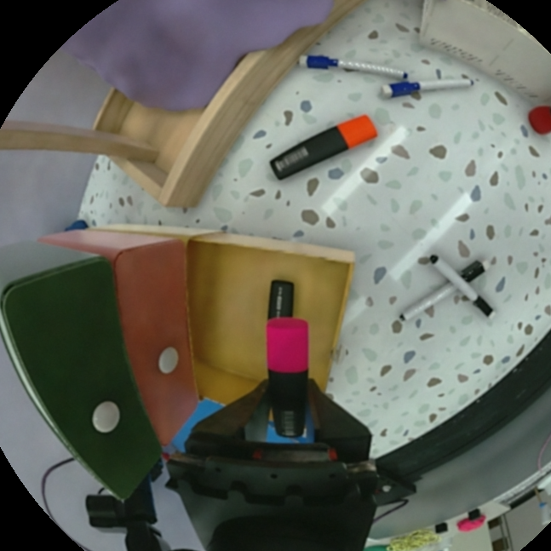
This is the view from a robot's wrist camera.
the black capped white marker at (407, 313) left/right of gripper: right
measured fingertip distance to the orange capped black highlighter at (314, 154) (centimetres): 20
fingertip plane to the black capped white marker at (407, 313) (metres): 0.06
